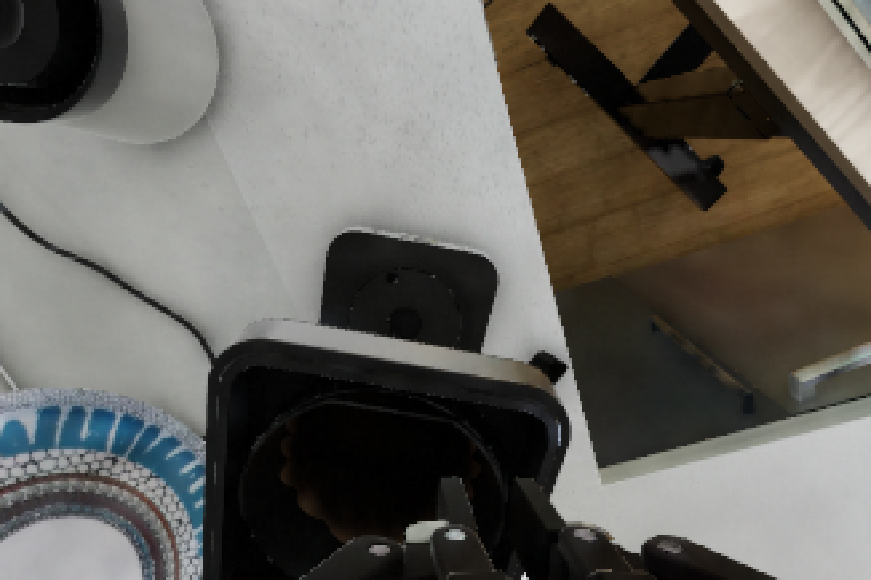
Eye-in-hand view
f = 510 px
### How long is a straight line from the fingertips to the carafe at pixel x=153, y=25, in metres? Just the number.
0.412

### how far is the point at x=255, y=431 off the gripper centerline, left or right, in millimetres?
102 to the left

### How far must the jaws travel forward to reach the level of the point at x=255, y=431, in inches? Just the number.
4.4

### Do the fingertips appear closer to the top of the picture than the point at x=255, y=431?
no

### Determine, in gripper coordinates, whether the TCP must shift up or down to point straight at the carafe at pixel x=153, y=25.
up

